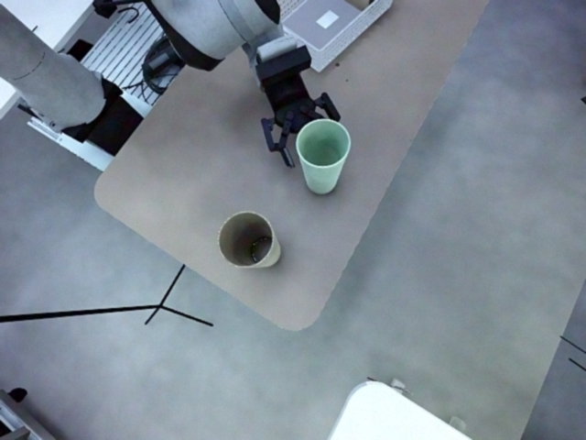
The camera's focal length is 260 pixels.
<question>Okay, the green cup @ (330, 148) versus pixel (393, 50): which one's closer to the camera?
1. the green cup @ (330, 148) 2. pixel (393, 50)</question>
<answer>1</answer>
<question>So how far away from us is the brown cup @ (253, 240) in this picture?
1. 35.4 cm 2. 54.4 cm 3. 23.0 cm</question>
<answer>2</answer>
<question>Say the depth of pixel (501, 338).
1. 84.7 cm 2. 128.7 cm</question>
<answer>2</answer>
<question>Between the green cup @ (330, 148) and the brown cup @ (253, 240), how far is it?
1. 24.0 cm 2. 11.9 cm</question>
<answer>1</answer>
